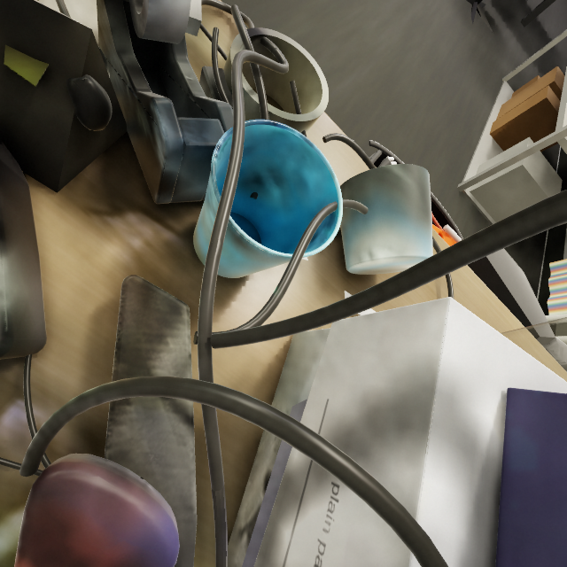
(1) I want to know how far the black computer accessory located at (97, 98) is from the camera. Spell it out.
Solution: Sixteen centimetres
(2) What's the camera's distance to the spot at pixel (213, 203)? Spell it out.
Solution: Fifteen centimetres
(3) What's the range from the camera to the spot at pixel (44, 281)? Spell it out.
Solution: Eighteen centimetres
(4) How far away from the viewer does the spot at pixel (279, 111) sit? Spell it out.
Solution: Twenty-two centimetres
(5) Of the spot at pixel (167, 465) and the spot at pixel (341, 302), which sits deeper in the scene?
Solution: The spot at pixel (167, 465)
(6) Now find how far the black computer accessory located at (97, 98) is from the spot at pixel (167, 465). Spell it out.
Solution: Twenty centimetres
